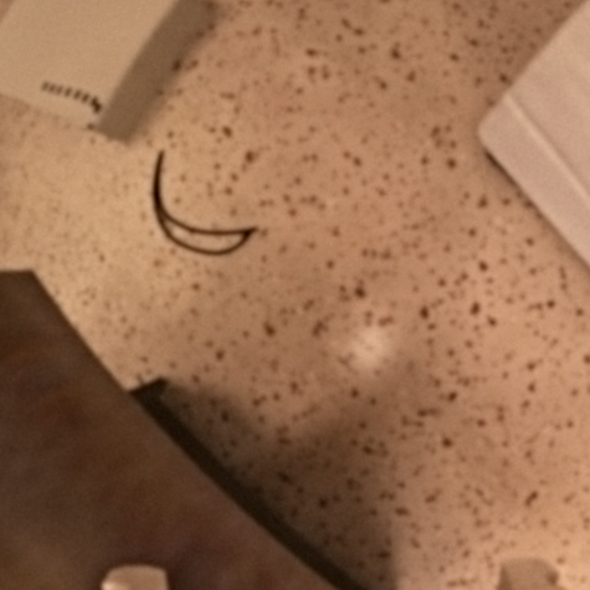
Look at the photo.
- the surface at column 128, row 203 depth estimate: 62 centimeters
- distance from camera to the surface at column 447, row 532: 51 centimeters
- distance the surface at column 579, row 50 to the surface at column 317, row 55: 41 centimeters
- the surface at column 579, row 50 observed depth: 22 centimeters
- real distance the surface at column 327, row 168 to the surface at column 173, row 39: 37 centimeters
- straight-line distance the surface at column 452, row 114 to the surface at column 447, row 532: 65 centimeters
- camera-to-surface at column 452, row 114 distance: 49 centimeters
